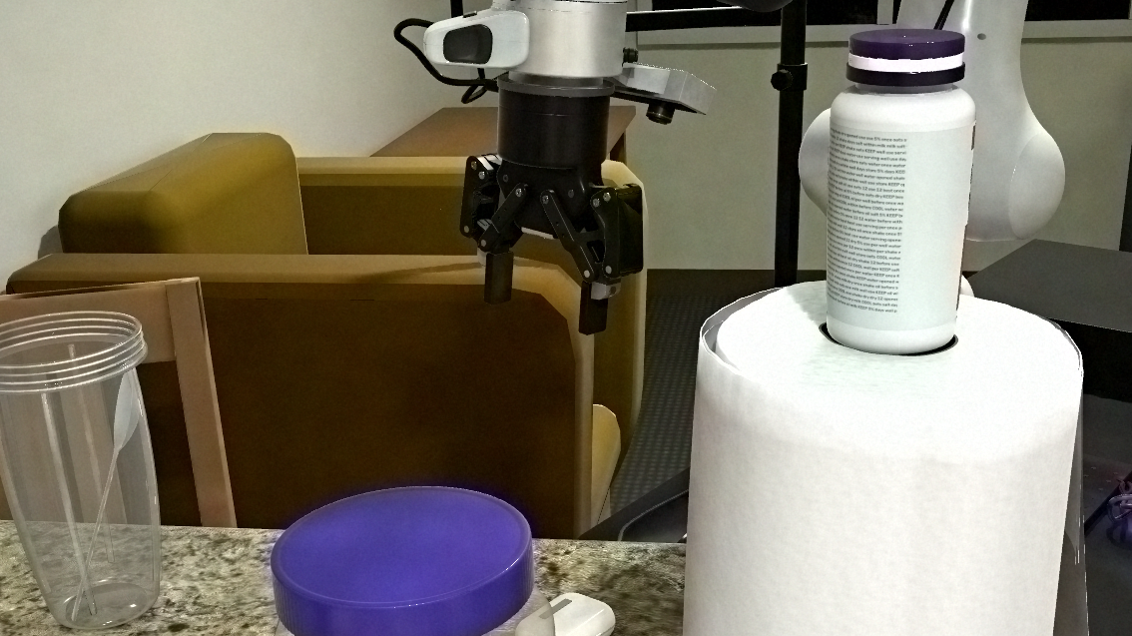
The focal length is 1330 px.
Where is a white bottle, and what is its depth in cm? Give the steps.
Location: (902, 149)
Endpoints: (892, 354), (905, 60)
Apparent size = √((905 - 892)² + (354 - 60)²) = 294 px
Physical size ≈ 9.9 cm
Depth = focal length × physical size / apparent size = 1330 × 9.9 / 294 = 44.8 cm
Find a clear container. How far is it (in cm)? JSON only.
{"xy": [56, 377], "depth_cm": 76.3}
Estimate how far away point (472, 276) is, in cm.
179.5
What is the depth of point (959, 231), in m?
0.453
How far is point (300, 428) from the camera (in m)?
1.895
